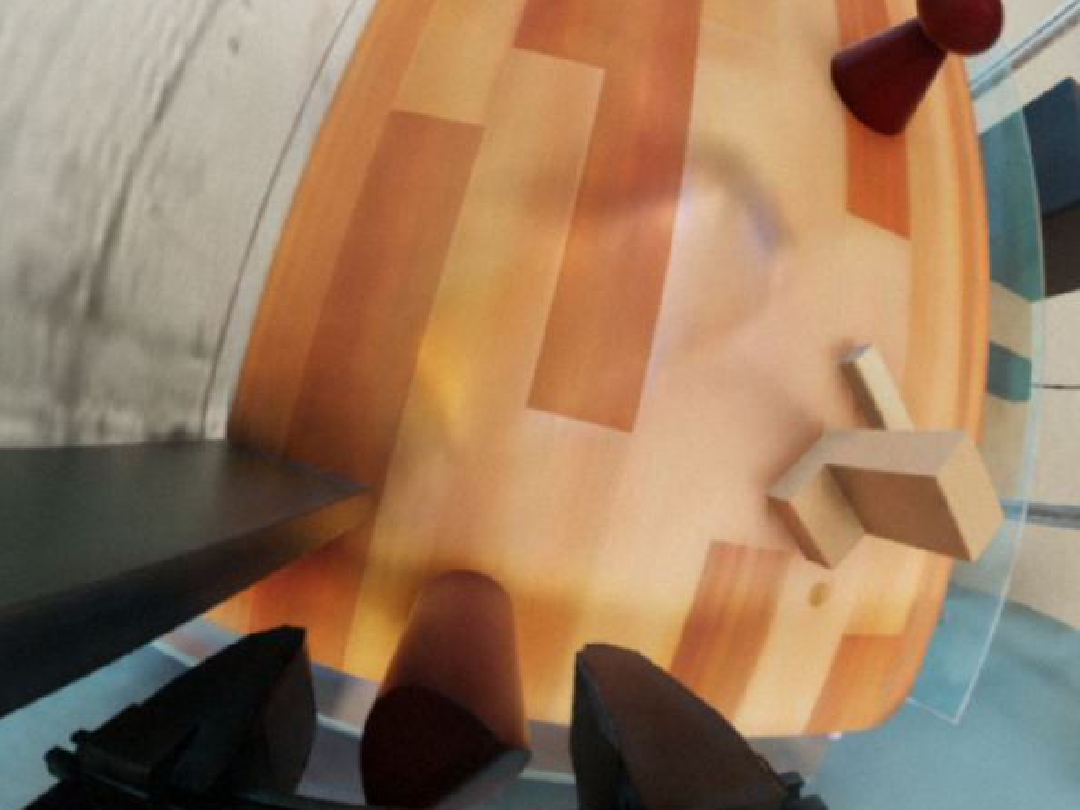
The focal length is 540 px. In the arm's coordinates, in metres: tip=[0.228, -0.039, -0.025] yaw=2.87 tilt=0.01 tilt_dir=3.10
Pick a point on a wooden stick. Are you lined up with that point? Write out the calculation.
Wooden stick: at (863, 370)
Going straight down, the gripper lands at: (456, 615)
Error right in the image ≈ 0.116 m
Error up in the image ≈ 0.064 m
Image right, in the arm's axes = (cos(yaw), sin(yaw)) = (cos(2.87), sin(2.87)) = (-0.963, 0.268)
Image up, in the arm's axes = (-sin(yaw), cos(yaw)) = (-0.268, -0.963)
Move = error right × image right + error up × image up = 0.116 × (-0.963, 0.268) + 0.064 × (-0.268, -0.963) = (-0.129, -0.031) m
New position = tip + move = (0.228, -0.039) + (-0.129, -0.031) = (0.099, -0.070) m
Distance to move = √((-0.129)² + (-0.031)²) = 0.133 m
Lined up (within 0.02 m)? 0.133 ≥ 0.02, so no
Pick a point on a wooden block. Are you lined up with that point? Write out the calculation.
Wooden block: at (848, 474)
Going straight down, the gripper lands at: (456, 615)
Error right in the image ≈ 0.099 m
Error up in the image ≈ 0.036 m
Image right, in the arm's axes = (cos(yaw), sin(yaw)) = (cos(2.87), sin(2.87)) = (-0.963, 0.268)
Image up, in the arm's axes = (-sin(yaw), cos(yaw)) = (-0.268, -0.963)
Move = error right × image right + error up × image up = 0.099 × (-0.963, 0.268) + 0.036 × (-0.268, -0.963) = (-0.105, -0.008) m
New position = tip + move = (0.228, -0.039) + (-0.105, -0.008) = (0.123, -0.047) m
Distance to move = √((-0.105)² + (-0.008)²) = 0.105 m
Lined up (within 0.02 m)? 0.105 ≥ 0.02, so no
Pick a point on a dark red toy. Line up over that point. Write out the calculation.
Dark red toy: at (887, 90)
Going straight down, the gripper lands at: (456, 615)
Error right in the image ≈ 0.143 m
Error up in the image ≈ 0.156 m
Image right, in the arm's axes = (cos(yaw), sin(yaw)) = (cos(2.87), sin(2.87)) = (-0.963, 0.268)
Image up, in the arm's axes = (-sin(yaw), cos(yaw)) = (-0.268, -0.963)
Move = error right × image right + error up × image up = 0.143 × (-0.963, 0.268) + 0.156 × (-0.268, -0.963) = (-0.180, -0.112) m
New position = tip + move = (0.228, -0.039) + (-0.180, -0.112) = (0.048, -0.151) m
Distance to move = √((-0.180)² + (-0.112)²) = 0.212 m
Already lined up (within 0.02 m)? 0.212 ≥ 0.02, so no
